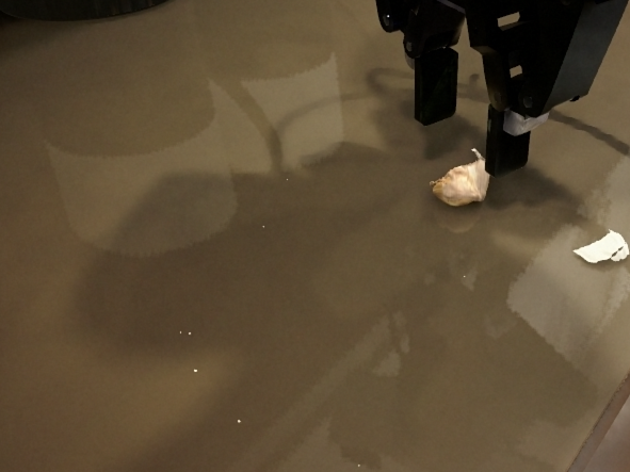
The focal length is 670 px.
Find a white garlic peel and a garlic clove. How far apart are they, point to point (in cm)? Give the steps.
White garlic peel: pixel (595, 248), depth ≈ 32.0 cm
Garlic clove: pixel (465, 185), depth ≈ 34.0 cm
Offset across the image ≈ 6.8 cm
Depth offset = 34.0 − 32.0 = 2.0 cm
Distance = √(offset across the image² + depth offset²) = √(6.8² + 2.0²) = 7.1 cm
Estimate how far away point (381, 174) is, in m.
0.373
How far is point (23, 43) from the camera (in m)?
0.503
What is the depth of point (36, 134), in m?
0.406
